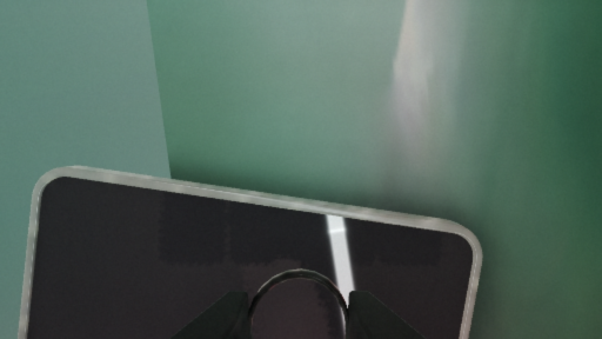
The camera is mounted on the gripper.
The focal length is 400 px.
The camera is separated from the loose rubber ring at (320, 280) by 3.4 in.
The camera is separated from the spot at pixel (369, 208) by 5.8 in.
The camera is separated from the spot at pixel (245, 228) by 5.6 in.
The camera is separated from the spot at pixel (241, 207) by 5.6 in.
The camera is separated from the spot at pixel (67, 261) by 5.6 in.
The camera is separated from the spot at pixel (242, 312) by 3.1 in.
